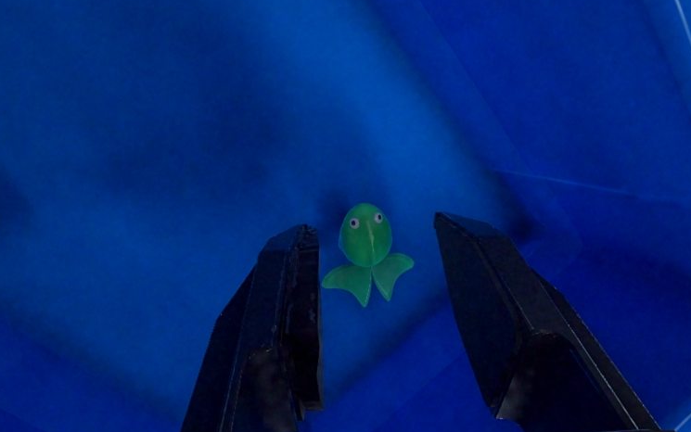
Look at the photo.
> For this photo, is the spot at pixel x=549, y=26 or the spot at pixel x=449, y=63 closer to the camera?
the spot at pixel x=549, y=26
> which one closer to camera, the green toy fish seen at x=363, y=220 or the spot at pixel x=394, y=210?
the green toy fish seen at x=363, y=220
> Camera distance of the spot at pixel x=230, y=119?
118 mm
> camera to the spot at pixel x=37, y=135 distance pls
108 mm
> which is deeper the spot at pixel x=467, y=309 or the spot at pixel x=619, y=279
the spot at pixel x=619, y=279
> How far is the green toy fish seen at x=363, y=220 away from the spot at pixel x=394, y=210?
40 mm
